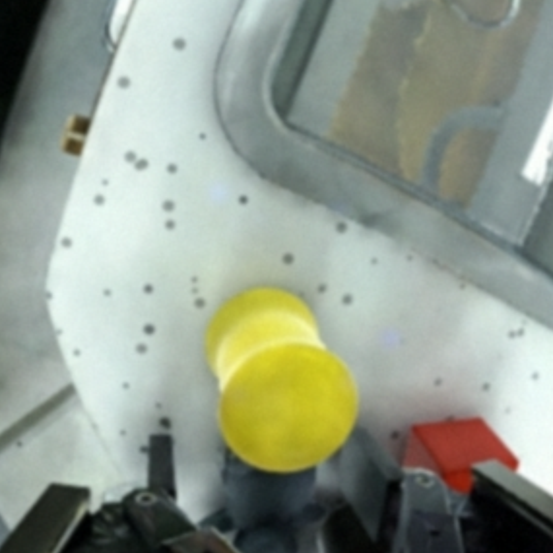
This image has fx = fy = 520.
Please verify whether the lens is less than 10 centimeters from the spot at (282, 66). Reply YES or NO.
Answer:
NO
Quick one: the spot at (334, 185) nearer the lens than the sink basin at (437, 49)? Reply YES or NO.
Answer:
YES
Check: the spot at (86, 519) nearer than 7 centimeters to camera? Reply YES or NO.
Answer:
NO
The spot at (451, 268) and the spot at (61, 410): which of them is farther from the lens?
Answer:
the spot at (61, 410)
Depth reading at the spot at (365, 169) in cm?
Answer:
14.1 centimeters
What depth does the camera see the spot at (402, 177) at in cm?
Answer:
21.8 centimeters
